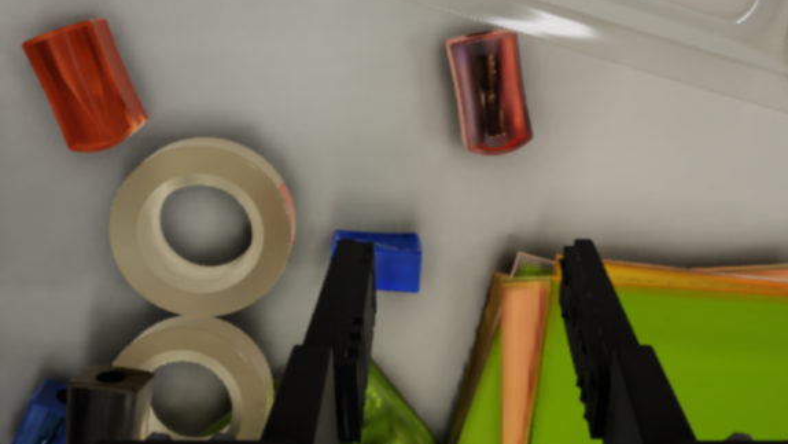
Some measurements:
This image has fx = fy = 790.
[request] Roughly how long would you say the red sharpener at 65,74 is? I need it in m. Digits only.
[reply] 0.034
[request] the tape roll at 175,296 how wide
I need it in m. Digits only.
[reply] 0.051
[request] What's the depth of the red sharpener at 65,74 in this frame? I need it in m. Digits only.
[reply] 0.209
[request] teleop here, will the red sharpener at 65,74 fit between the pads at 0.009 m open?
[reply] No.
